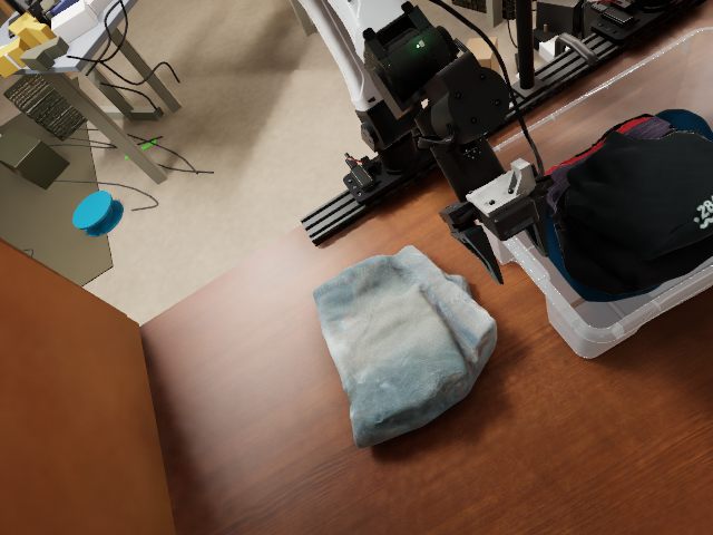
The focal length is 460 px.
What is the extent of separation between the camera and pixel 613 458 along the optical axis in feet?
1.665

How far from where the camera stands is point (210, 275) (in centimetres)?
185.7

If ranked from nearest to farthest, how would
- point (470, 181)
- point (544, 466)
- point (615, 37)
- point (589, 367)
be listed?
point (470, 181)
point (544, 466)
point (589, 367)
point (615, 37)

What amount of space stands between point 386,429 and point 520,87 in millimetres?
601

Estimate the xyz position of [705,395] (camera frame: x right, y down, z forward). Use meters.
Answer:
(0.390, 0.142, 0.508)

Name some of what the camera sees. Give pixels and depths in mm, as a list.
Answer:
- small black folded cloth (658, 207): 526 mm
- light blue folded garment (379, 320): 644 mm

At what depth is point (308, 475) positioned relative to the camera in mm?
606

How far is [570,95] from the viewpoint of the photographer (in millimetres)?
771

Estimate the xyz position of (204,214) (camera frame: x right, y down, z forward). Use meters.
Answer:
(-0.683, -0.238, 2.049)

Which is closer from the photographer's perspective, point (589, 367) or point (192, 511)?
point (589, 367)

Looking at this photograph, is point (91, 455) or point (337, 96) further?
point (337, 96)

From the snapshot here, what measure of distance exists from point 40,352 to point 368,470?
44.1 cm

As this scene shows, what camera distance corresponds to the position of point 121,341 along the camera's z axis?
0.757 m

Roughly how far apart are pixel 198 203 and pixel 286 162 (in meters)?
0.454

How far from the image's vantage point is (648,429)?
0.510 metres

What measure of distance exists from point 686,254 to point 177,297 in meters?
1.737

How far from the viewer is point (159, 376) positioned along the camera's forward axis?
764mm

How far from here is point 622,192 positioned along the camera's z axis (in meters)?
0.552
